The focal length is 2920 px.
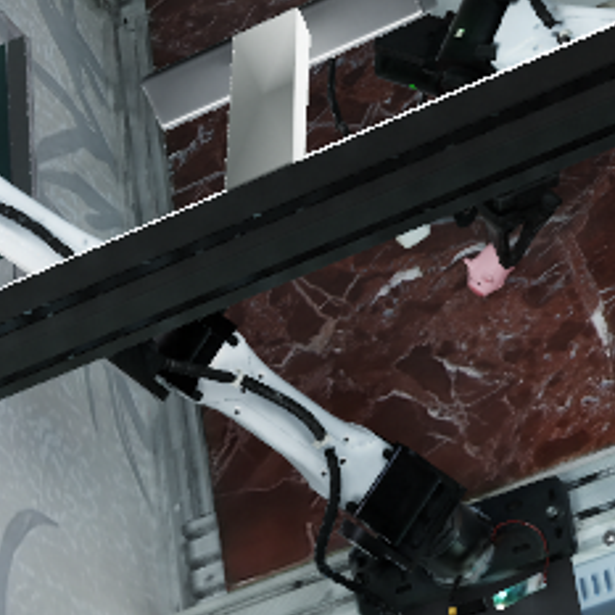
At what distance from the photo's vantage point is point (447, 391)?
2551 millimetres

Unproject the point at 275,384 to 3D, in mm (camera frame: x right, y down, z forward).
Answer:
(-25, 60, 2279)

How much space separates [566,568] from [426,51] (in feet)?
1.44

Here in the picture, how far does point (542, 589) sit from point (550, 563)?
0.077ft

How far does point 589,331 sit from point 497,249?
0.11 metres

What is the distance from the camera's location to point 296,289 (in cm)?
267.9

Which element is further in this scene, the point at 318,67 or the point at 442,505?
the point at 318,67

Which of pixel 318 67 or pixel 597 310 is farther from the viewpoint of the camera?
pixel 318 67

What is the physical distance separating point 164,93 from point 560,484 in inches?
36.27

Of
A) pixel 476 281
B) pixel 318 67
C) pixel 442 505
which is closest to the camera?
pixel 442 505

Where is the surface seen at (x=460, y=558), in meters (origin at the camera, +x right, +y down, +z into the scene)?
(0.126, 0.207, 2.412)

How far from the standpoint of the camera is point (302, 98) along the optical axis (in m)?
1.52

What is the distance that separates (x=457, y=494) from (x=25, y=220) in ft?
1.52

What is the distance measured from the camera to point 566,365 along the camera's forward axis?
250.3 cm

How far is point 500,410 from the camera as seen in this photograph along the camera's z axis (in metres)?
2.52

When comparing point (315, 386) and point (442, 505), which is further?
point (315, 386)

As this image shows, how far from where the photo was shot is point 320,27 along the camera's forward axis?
1.57 metres

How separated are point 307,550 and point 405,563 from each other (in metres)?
0.19

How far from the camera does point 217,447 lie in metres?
2.65

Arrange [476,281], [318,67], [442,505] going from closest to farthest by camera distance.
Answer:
[442,505] < [476,281] < [318,67]

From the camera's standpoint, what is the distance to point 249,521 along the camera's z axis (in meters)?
2.60

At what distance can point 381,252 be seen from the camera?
2.65 meters

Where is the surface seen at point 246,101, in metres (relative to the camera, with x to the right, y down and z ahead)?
(-0.032, -0.107, 1.532)
